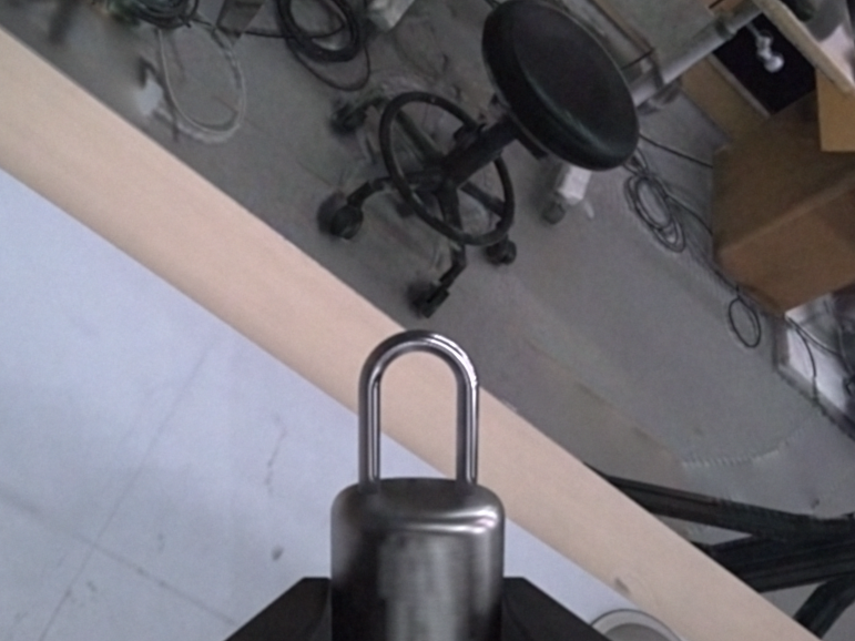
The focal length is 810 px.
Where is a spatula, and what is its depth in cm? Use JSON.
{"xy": [447, 624], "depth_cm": 9.8}
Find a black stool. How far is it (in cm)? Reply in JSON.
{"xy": [547, 83], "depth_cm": 122.0}
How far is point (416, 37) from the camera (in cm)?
185.6
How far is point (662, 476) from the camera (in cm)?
170.5
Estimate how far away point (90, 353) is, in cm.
38.3
